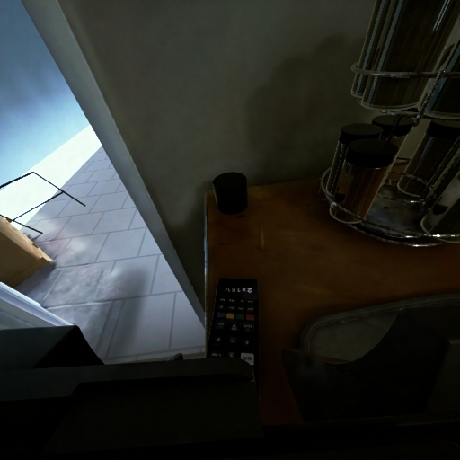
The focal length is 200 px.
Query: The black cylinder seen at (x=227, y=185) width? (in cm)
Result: 5.3
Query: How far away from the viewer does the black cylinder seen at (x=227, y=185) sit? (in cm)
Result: 29.7
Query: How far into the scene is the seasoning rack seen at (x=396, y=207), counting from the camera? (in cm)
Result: 27.3
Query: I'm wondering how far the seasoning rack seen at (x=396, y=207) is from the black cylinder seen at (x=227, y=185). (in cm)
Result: 24.0
